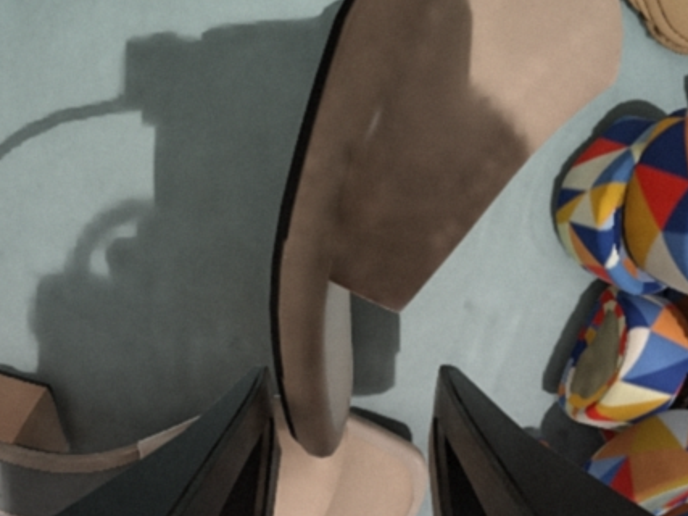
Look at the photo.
Find the depth of the spot at (277, 508). Round it.
14cm
Find the depth of the beige heeled mule at (501, 41). Round it.
6cm
Find the depth of the spot at (158, 291). Round it.
16cm
Find the depth of the spot at (181, 384). Round it.
18cm
